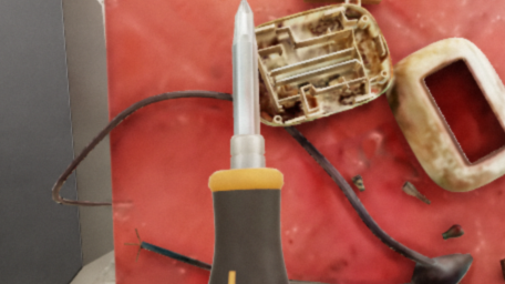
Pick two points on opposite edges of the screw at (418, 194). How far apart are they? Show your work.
True span ≈ 1.9 cm
Edge pixels: (402, 184), (430, 202)
Span in the image = √((430 - 402)² + (202 - 184)²) = 33 px
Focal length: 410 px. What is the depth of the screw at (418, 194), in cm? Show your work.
Depth = focal length · true span / span in the image = 410 · 1.9 / 33 = 23.6 cm
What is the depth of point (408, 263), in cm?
22.9
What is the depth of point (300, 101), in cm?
23.2
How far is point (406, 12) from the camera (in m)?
0.25
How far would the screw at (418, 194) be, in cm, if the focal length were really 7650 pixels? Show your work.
Depth = focal length · true span / span in the image = 7650 · 1.9 / 33 = 440.5 cm
